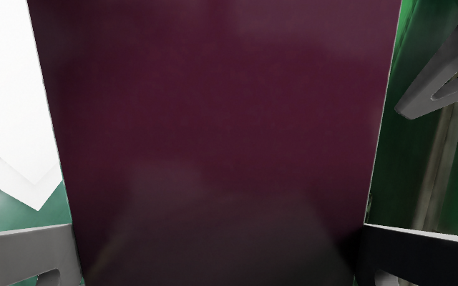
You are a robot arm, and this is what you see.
remaining stroke from the jaw tips to the paper sheet seen at x=35, y=194: 132 millimetres
the paper sheet seen at x=35, y=194 left/right of gripper: Left
